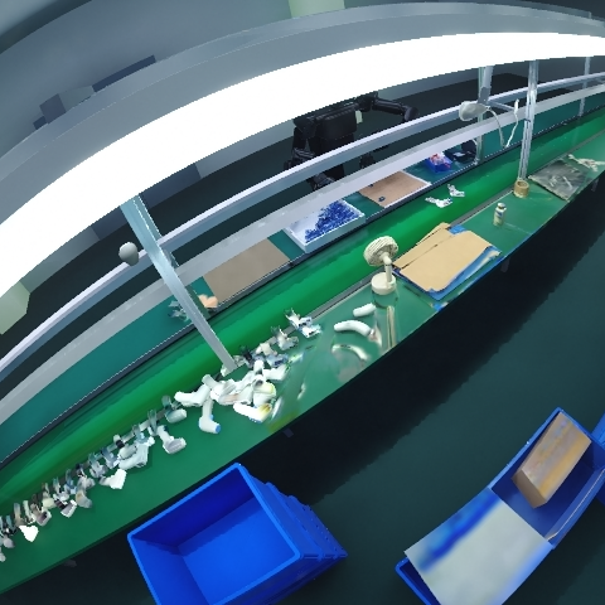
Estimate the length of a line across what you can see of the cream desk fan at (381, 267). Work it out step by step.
Actual size: about 25.8 cm
Endpoints: (381, 236), (381, 294)
Apparent size = 294 - 236 = 58 px
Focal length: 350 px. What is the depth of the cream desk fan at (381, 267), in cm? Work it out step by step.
Distance from the camera = focal length * actual size / apparent size = 350 * 25.8 / 58 = 155.7 cm
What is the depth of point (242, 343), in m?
1.462
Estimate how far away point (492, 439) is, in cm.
178.2
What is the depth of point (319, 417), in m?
2.039
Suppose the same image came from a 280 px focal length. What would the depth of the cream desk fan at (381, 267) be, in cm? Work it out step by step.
Distance from the camera = focal length * actual size / apparent size = 280 * 25.8 / 58 = 124.6 cm
